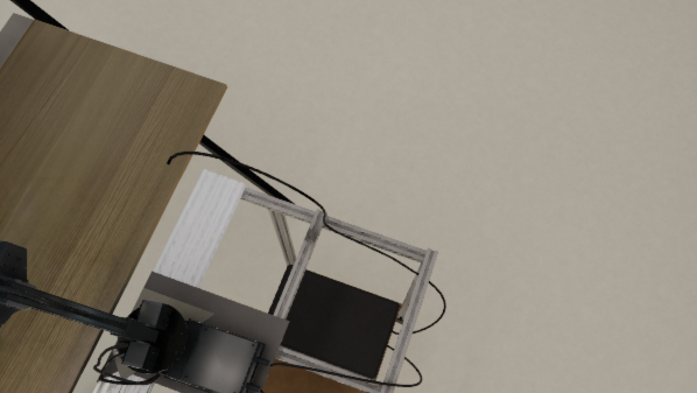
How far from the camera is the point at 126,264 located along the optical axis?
114.0 cm

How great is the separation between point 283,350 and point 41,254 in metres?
0.440

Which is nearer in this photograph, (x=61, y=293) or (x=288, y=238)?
(x=61, y=293)

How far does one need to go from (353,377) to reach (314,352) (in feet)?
0.926

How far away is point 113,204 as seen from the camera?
3.854 ft

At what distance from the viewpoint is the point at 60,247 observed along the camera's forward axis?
1149 mm

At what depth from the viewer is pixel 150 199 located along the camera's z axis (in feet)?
3.865

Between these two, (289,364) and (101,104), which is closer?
(289,364)

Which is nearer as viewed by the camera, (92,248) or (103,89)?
(92,248)

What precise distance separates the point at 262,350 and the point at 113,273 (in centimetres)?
28.9

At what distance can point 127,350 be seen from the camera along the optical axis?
961 millimetres

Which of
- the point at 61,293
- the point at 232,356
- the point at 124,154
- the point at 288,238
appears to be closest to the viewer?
the point at 232,356

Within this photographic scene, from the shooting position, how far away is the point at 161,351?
1.006 m

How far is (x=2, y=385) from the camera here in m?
1.075

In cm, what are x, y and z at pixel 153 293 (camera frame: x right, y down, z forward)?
(-32.4, 15.9, 112.2)

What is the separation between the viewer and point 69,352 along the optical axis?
42.98 inches

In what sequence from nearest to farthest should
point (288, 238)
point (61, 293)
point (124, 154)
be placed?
point (61, 293) < point (124, 154) < point (288, 238)

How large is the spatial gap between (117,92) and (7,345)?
18.54 inches

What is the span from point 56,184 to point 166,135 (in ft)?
0.666

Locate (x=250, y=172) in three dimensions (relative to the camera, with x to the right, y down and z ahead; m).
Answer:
(-0.260, -0.066, 1.754)

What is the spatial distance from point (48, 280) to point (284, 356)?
413mm

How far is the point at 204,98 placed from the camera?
1.246 m

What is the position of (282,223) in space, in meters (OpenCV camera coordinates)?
(-0.128, 0.051, 1.295)
